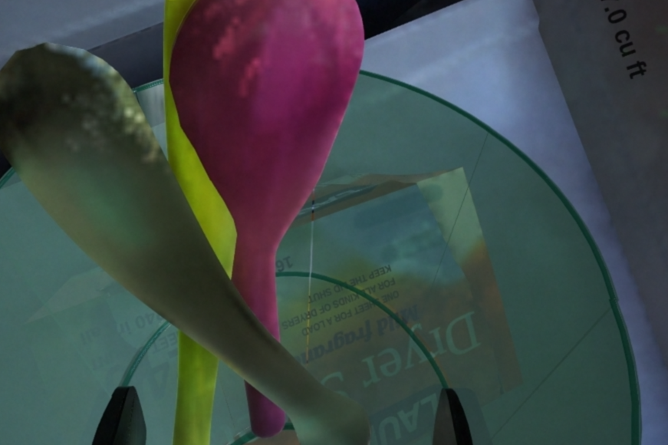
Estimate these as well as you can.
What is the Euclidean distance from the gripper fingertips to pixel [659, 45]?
359 millimeters

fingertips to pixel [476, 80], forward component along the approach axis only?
277 millimeters

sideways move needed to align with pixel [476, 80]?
130 millimeters to the right

